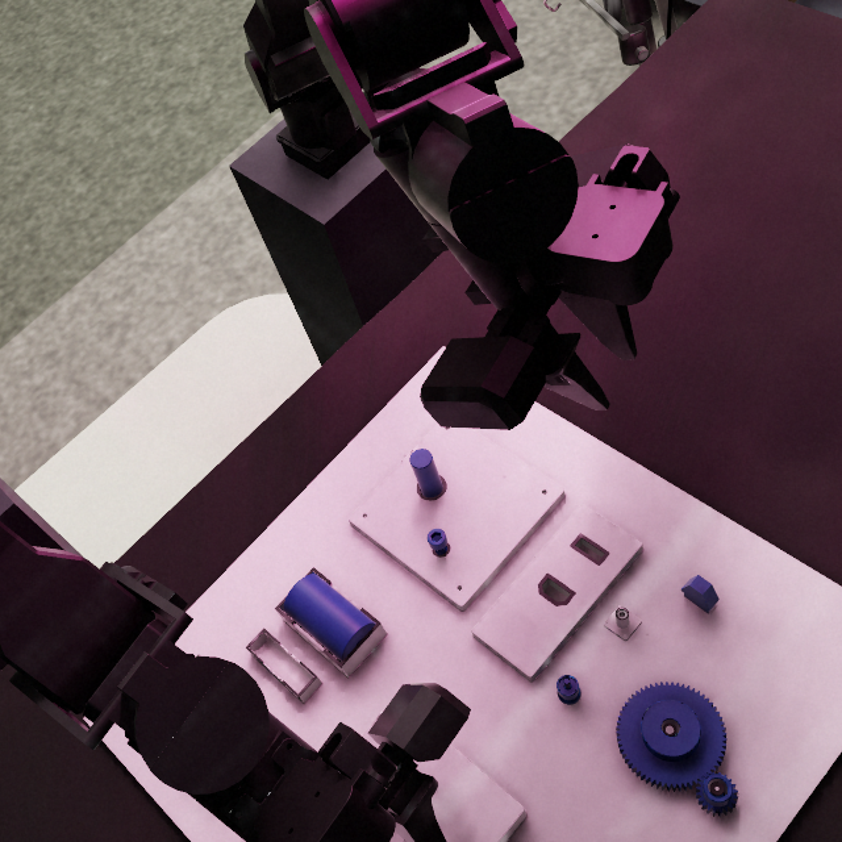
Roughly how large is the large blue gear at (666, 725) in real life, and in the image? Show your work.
Actual size ≈ 6.3 cm
Endpoints: (646, 685), (696, 786)
Size in pixels = √((696 - 646)² + (786 - 685)²) = 113 px
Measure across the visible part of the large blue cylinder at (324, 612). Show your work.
Actual size ≈ 5.9 cm
Endpoints: (293, 586), (358, 642)
Size in pixels = √((358 - 293)² + (642 - 586)²) = 86 px
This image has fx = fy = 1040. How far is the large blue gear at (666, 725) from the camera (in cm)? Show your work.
Distance = focal length × actual size / size in pixels = 1040 × 6.3 / 113 = 58.0 cm
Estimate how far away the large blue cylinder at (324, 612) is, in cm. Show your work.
Distance = focal length × actual size / size in pixels = 1040 × 5.9 / 86 = 71.3 cm
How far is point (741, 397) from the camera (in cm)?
73.9
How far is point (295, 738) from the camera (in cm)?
53.9
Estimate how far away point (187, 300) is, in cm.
205.0
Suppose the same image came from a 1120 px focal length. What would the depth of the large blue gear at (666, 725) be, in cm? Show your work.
Distance = focal length × actual size / size in pixels = 1120 × 6.3 / 113 = 62.4 cm
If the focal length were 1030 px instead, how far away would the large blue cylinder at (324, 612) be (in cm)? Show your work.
Distance = focal length × actual size / size in pixels = 1030 × 5.9 / 86 = 70.7 cm
